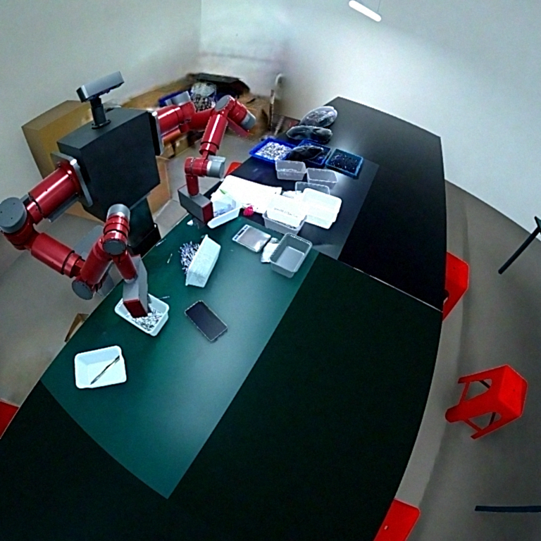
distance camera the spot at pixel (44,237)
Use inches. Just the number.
24.9

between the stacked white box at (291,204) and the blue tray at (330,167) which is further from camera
blue tray

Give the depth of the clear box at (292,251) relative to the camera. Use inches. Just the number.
43.7

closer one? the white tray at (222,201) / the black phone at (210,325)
black phone

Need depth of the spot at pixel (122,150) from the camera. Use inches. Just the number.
29.6

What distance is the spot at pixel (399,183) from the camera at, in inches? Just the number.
61.9

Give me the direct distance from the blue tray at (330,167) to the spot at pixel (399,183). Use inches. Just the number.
18.7

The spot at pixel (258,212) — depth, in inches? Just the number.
48.9

